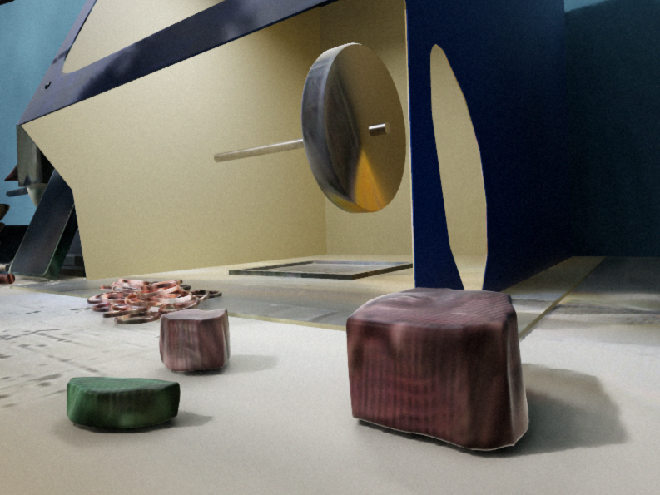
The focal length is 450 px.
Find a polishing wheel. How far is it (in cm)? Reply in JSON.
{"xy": [341, 150], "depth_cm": 35.3}
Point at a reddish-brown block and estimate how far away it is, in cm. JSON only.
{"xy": [449, 382], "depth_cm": 7.9}
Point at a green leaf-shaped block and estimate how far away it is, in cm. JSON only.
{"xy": [103, 397], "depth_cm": 9.2}
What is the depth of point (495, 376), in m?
0.079
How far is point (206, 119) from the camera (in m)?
0.502
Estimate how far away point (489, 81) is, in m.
0.247
